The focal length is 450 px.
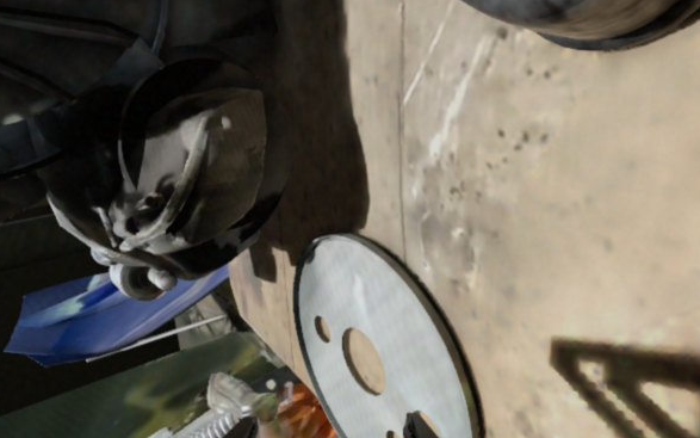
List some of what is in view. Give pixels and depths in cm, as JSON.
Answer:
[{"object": "round plate", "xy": [378, 285], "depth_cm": 27.4}]

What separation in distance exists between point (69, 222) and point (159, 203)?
9.8cm

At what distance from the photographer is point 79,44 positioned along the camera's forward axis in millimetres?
215

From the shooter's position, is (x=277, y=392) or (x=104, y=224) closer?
(x=104, y=224)

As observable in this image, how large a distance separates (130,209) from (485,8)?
193 mm

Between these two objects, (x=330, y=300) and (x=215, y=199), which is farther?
(x=330, y=300)

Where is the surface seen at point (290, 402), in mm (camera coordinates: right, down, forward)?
(-108, 330, 825)

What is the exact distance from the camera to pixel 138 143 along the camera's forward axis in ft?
0.74

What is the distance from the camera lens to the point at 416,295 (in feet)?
0.80

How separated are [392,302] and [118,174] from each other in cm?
16.5

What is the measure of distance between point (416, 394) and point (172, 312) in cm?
79.0

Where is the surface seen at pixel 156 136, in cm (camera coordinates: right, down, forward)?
(-9.7, -4.1, 22.4)

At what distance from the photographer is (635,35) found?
0.432 ft

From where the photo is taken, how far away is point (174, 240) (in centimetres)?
22.9

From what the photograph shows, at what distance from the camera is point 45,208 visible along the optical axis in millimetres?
1709

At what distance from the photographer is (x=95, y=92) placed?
0.743 feet

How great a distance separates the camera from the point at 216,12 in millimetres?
282

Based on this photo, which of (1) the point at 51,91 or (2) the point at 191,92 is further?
(2) the point at 191,92
